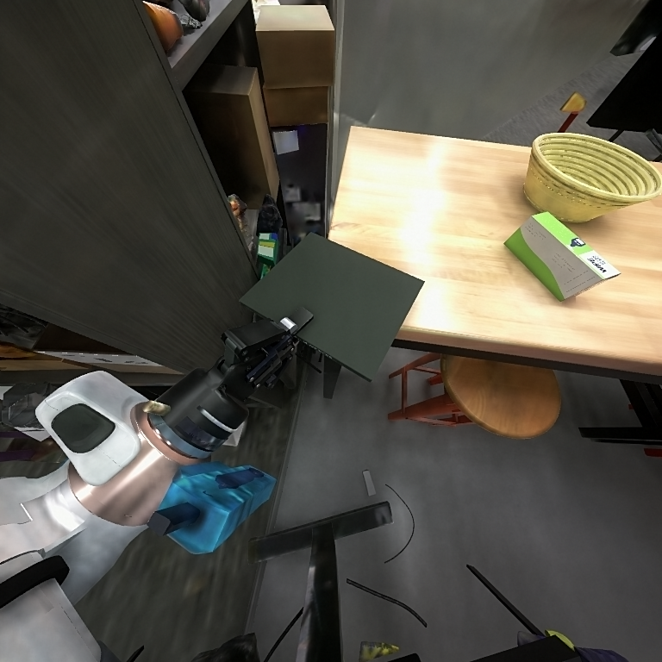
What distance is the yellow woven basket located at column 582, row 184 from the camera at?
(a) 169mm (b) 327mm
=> (b)
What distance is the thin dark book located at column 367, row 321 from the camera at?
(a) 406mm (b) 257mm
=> (b)
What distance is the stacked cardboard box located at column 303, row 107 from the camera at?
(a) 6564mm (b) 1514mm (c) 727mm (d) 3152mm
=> (c)
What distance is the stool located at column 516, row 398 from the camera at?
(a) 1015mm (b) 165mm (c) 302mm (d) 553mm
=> (d)
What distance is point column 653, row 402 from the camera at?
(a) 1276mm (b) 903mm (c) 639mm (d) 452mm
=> (b)
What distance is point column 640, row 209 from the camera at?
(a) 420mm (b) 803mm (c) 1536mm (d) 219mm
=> (a)
